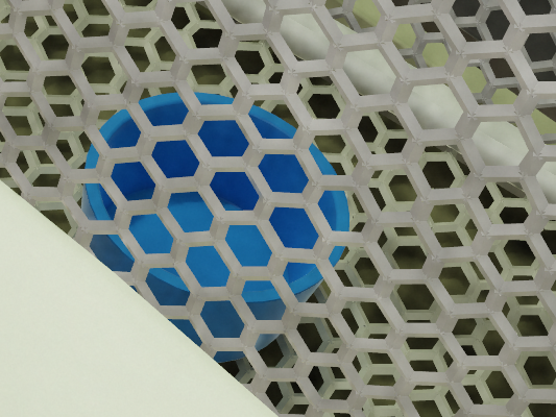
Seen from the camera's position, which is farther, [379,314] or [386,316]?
[379,314]

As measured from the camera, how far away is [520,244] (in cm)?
106.2

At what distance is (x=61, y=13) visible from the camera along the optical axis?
26.28 inches

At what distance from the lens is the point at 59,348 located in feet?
1.34

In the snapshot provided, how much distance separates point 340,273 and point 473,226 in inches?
3.26

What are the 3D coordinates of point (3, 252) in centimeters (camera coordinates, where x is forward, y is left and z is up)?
(41.8, 5.3, -0.9)

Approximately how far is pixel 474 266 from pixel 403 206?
0.172ft

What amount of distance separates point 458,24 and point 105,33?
6.93 inches

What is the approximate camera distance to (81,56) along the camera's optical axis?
0.68 m

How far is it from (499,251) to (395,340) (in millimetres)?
336

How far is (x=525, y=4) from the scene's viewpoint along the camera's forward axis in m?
1.08

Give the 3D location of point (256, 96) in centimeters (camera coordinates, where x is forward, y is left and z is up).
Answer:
(65.1, 0.7, 3.4)

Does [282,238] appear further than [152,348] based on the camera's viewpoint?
Yes

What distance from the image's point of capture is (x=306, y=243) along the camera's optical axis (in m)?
0.95

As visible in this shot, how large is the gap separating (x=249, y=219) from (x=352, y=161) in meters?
0.39

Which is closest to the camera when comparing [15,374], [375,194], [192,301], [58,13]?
[15,374]

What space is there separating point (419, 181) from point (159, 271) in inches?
9.87

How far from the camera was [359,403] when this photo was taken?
71.4 cm

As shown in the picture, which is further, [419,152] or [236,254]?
[236,254]

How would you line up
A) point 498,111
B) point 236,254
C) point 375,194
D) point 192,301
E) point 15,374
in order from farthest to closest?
point 375,194 → point 236,254 → point 192,301 → point 498,111 → point 15,374

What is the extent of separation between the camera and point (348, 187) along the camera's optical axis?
2.155ft

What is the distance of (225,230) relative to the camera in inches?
27.31

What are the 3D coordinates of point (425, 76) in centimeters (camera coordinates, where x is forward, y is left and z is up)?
(61.8, -4.2, 3.8)
